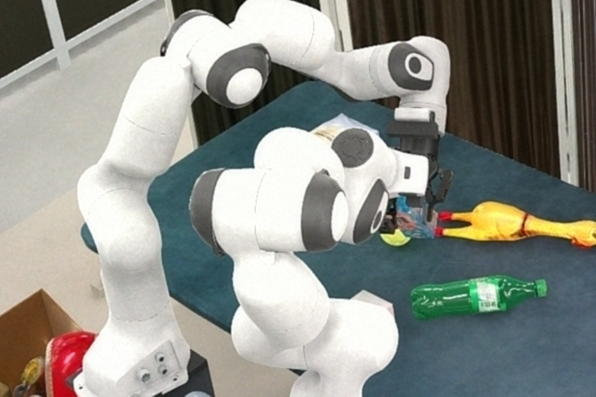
In the real world, how long is the green plastic bottle at (465, 293)? Report lengths in feet. Leave out the unit.
=> 0.8
Looking at the green plastic bottle at (465, 293), how wide is it? Report lengths in feet. Leave out the unit.
=> 0.2
How far away from the viewer does the green plastic bottle at (465, 293) sit? Report lengths in feet. Leave out the unit.
=> 9.5
